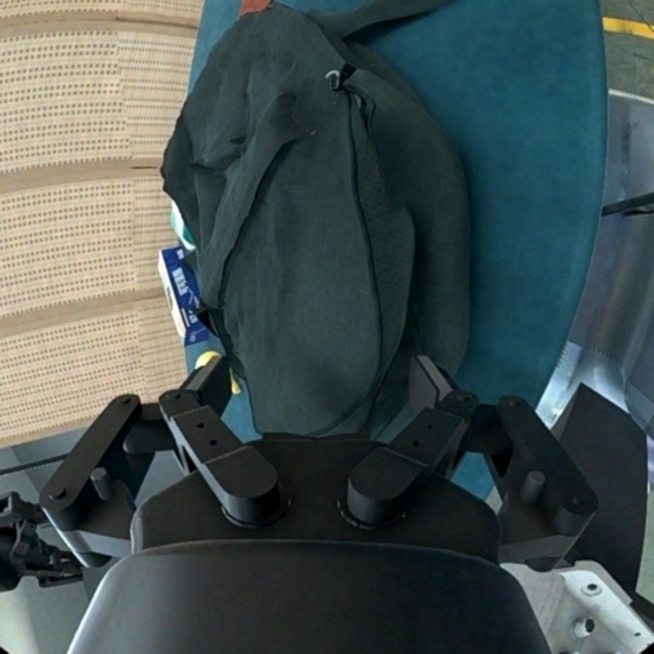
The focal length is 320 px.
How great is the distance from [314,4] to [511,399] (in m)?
0.390

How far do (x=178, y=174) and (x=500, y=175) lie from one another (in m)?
0.343

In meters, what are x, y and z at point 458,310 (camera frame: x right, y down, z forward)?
(0.070, -0.009, 0.162)

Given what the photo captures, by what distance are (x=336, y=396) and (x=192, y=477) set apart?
0.100 m

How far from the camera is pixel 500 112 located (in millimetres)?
142

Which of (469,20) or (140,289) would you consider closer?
(469,20)

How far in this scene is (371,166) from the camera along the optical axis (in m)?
0.137

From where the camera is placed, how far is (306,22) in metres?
0.152

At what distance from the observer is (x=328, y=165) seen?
0.493 feet

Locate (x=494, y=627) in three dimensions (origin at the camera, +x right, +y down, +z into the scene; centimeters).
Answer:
(1.6, 2.9, 1.9)

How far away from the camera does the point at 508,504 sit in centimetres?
6.4

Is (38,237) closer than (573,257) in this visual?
No

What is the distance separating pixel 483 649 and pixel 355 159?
0.531 feet

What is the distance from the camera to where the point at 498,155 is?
152 mm

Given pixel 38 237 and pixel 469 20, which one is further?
pixel 38 237

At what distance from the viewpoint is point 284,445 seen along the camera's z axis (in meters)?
0.083

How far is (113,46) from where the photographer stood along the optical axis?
0.515 m
